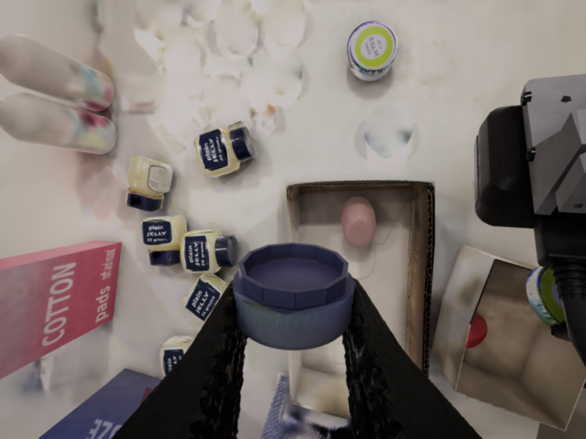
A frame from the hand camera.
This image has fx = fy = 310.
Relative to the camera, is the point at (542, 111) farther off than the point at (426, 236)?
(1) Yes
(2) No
2
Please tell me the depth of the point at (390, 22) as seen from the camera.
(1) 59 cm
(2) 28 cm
2
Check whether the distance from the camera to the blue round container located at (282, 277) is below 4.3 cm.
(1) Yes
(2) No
2
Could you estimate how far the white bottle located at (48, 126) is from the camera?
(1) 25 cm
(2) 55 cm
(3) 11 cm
1
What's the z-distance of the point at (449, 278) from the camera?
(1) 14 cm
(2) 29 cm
2
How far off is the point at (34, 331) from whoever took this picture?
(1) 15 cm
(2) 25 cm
2
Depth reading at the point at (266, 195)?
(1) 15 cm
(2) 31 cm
2
